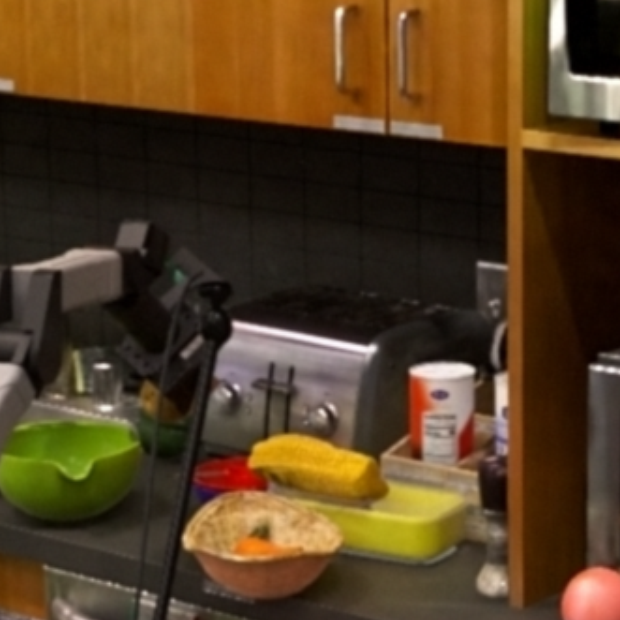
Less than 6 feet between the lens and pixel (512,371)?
no
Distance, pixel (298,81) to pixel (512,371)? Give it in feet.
~1.8 feet
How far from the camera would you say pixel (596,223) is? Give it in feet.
~9.2 feet
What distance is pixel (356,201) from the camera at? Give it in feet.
~11.4 feet
